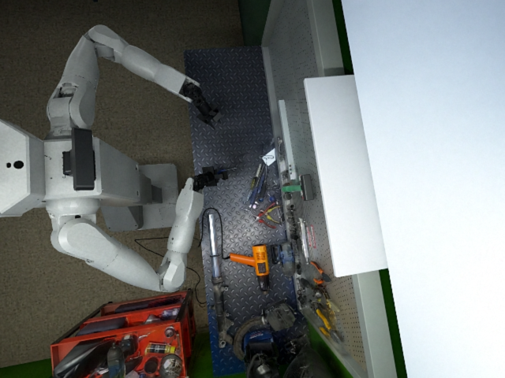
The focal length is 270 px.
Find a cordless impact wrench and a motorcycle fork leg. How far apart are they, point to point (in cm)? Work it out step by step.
Cordless impact wrench: at (277, 255), depth ~ 138.3 cm
Motorcycle fork leg: at (224, 325), depth ~ 136.3 cm
Difference in the image plane ~ 44.7 cm
Depth difference = 138.3 - 136.3 = 2.0 cm
Straight-line distance = sqrt(difference in the image plane**2 + depth difference**2) = sqrt(44.7**2 + 2.0**2) = 44.7 cm
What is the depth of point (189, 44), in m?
2.464
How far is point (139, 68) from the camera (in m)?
1.131
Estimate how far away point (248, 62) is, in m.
1.558
